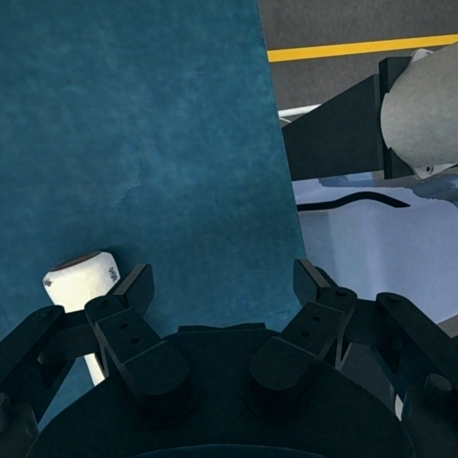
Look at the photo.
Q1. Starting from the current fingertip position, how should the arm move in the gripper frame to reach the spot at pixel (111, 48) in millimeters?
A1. Left 121 mm, up 186 mm, forward 167 mm

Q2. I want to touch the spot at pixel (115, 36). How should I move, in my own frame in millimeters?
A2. Left 115 mm, up 198 mm, forward 170 mm

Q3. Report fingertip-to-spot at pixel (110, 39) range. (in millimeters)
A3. Roughly 284 mm

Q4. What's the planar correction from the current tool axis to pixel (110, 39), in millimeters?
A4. Left 121 mm, up 194 mm

